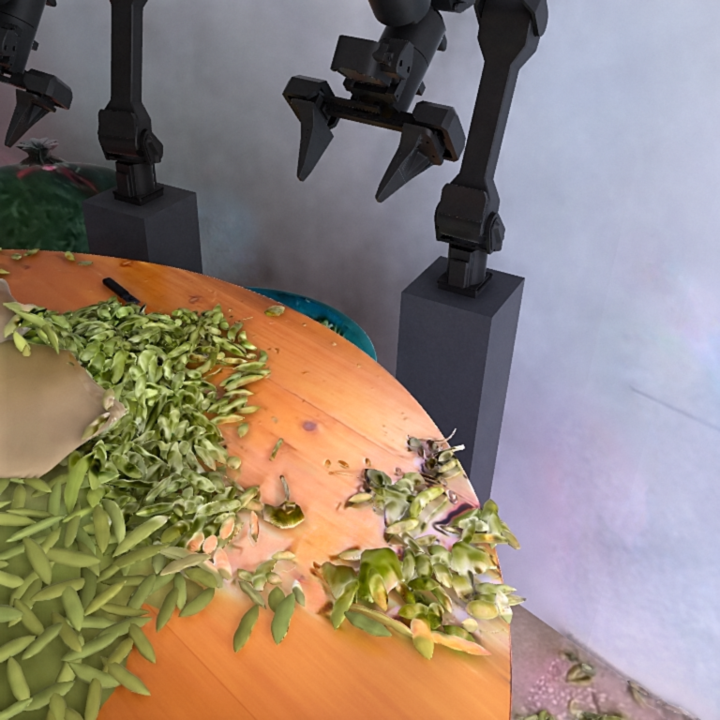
Q: How much distance lies between the dark green plant scrap near 273,517 and the green pods near 383,562, point to point? [inches]
A: 4.8 inches.
Q: If you measured straight from the surface at 430,343 to the surface at 418,12 with a ruler, what would you get? [inches]
A: 20.9 inches.
Q: Determine whether the green pods near 383,562 is positioned farther from the camera than the surface at 263,356.
A: No.
Q: Is the gap between the camera and the dark green plant scrap near 273,517 smaller than 20 inches?
A: No.
